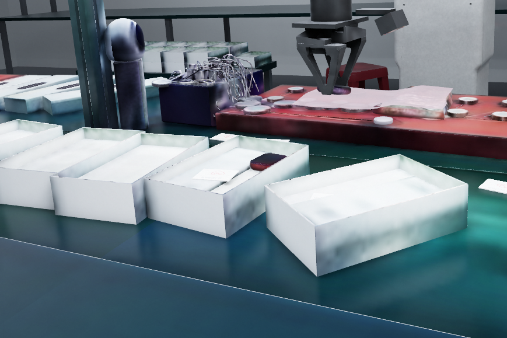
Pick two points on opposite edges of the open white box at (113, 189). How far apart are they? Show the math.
Real size ≈ 20.3 cm
Edge pixels: (62, 215), (208, 144)
Size in the image = √((208 − 62)² + (215 − 144)²) = 162 px
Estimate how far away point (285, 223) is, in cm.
53.1
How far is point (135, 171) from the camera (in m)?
0.683
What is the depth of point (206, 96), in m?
0.968
